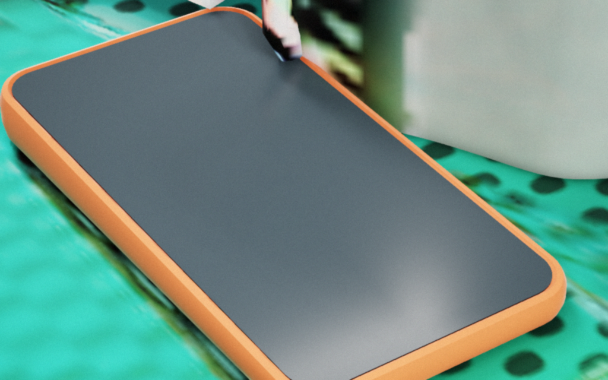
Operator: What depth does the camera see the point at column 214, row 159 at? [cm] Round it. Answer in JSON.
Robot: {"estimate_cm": 46}
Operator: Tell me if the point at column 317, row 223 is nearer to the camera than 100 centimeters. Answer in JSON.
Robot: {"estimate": true}
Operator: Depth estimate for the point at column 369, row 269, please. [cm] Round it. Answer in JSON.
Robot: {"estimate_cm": 43}
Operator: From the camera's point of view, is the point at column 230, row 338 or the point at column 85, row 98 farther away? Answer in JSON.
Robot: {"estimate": "point at column 85, row 98"}
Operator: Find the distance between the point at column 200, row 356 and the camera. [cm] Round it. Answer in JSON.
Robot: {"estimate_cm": 42}
